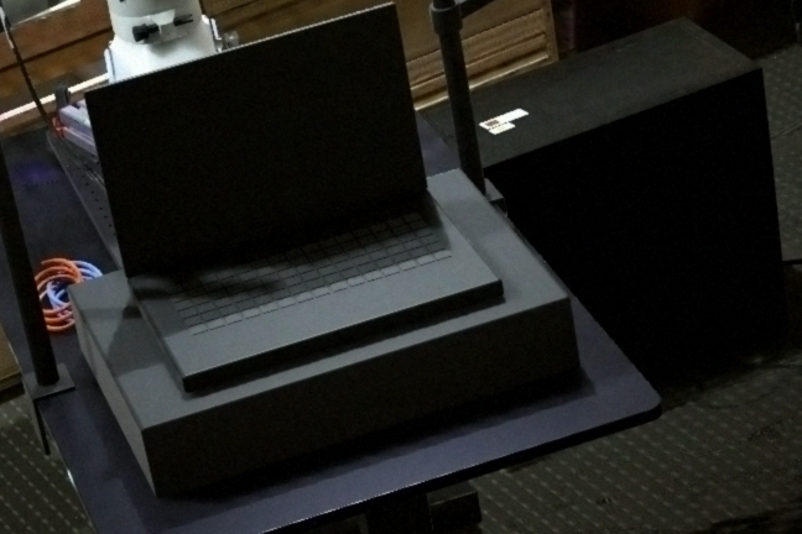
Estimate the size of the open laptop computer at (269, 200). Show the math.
Actual size ≈ 35.9 cm
Opposite edges: (118, 247), (421, 153)
Size in the image = √((421 - 118)² + (247 - 153)²) = 317 px
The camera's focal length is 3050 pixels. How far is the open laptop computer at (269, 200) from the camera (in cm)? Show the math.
Depth = focal length · actual size / size in the image = 3050 · 35.9 / 317 = 345.4 cm
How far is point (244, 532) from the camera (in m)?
3.104
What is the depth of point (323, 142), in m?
3.398
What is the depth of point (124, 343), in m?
3.312
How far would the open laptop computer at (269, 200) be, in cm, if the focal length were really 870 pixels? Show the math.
Depth = focal length · actual size / size in the image = 870 · 35.9 / 317 = 98.5 cm
